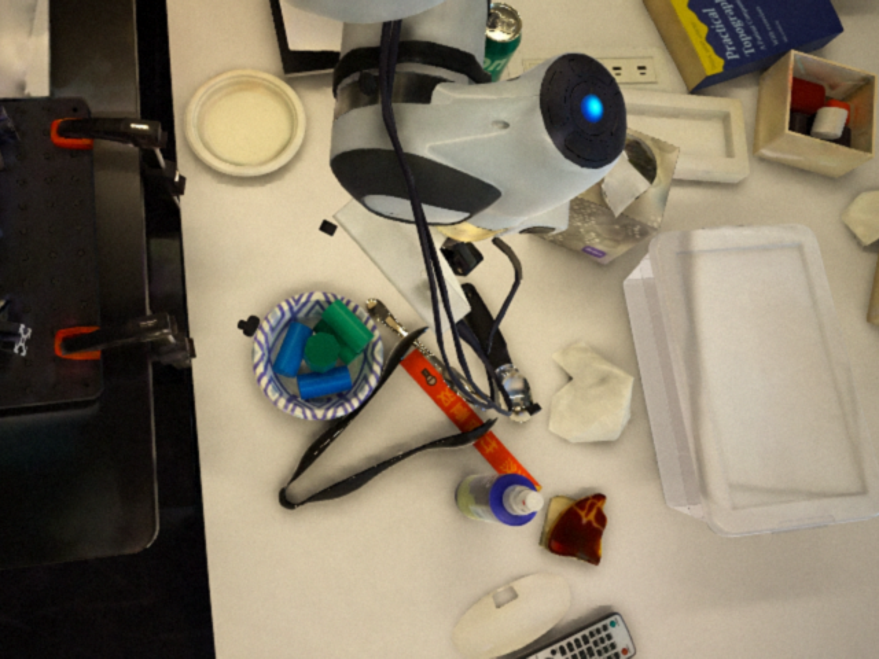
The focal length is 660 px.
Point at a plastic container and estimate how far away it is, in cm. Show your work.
Pixel: (794, 382)
Opposite edges: (735, 225), (800, 531)
Size in the image = √((800 − 735)² + (531 − 225)²) = 313 px
Physical size ≈ 33.8 cm
Depth = focal length × physical size / size in the image = 660 × 33.8 / 313 = 71.3 cm
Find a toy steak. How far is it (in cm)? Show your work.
Pixel: (566, 538)
Opposite edges: (571, 555), (587, 495)
Size in the image = √((587 − 571)² + (555 − 495)²) = 62 px
Physical size ≈ 7.2 cm
Depth = focal length × physical size / size in the image = 660 × 7.2 / 62 = 76.6 cm
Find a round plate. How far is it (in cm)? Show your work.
Pixel: (239, 109)
Opposite edges: (184, 122), (306, 122)
Size in the image = 306 − 184 = 122 px
Physical size ≈ 15.3 cm
Depth = focal length × physical size / size in the image = 660 × 15.3 / 122 = 82.8 cm
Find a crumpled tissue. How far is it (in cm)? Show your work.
Pixel: (576, 413)
Opposite edges: (590, 441), (593, 351)
Size in the image = √((593 − 590)² + (441 − 351)²) = 90 px
Physical size ≈ 11.0 cm
Depth = focal length × physical size / size in the image = 660 × 11.0 / 90 = 80.7 cm
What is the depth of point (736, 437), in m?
0.70
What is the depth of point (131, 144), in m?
0.65
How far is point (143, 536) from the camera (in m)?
0.59
